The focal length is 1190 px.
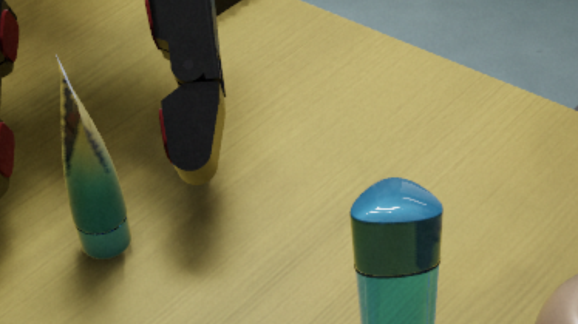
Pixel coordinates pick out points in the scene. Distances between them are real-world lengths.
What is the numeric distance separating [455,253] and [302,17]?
0.283 meters

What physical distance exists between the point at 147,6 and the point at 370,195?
0.238m

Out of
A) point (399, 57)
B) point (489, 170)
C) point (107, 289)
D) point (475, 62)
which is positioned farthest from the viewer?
point (475, 62)

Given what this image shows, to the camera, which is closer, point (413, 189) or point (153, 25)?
point (413, 189)

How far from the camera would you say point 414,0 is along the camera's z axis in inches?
90.37

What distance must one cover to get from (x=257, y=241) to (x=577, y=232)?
0.641 feet

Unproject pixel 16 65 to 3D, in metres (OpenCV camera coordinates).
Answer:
(-0.204, -0.072, 0.899)

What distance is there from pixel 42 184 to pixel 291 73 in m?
0.198

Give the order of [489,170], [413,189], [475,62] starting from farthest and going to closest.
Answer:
1. [475,62]
2. [489,170]
3. [413,189]

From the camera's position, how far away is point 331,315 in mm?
682

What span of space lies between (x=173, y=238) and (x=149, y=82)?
6.68 inches

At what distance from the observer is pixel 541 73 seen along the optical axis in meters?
2.088

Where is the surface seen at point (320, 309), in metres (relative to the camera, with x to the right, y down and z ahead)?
(0.018, 0.085, 0.687)

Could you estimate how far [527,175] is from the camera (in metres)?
0.764

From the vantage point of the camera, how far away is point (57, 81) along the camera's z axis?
88.0 centimetres

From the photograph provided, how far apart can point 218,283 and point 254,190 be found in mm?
84

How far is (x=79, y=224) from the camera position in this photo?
2.343 feet

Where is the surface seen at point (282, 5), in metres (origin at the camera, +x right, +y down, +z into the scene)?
(-0.005, -0.123, 0.939)

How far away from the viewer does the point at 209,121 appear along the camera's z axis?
2.310 ft

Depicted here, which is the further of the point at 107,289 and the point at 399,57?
the point at 399,57

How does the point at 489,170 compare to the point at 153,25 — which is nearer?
the point at 153,25

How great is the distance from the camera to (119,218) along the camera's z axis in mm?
716

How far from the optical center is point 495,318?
67.2 centimetres
